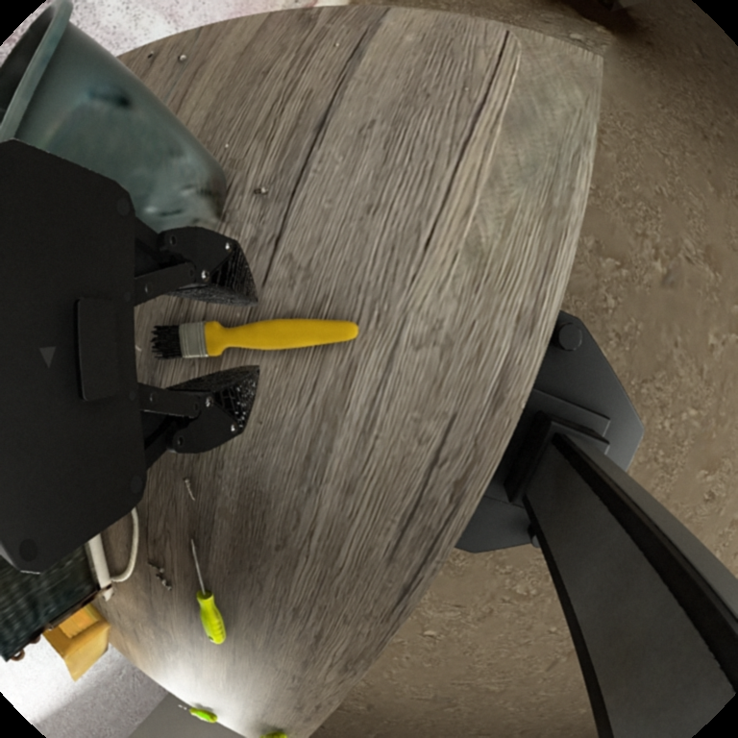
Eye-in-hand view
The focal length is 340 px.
d(the yellow handled brush at <210, 332>, the point at <211, 554>): 21.6 cm
distant one of the yellow handled brush at <210, 332>, the point at <211, 554>: the point at <211, 554>
estimated depth of the neon yellow screwdriver at <209, 619>: 26.3 cm
sensor-to-point at <689, 500> distance: 78.9 cm
the point at <263, 527> distance from the neon yellow screwdriver at <209, 619>: 16.1 cm
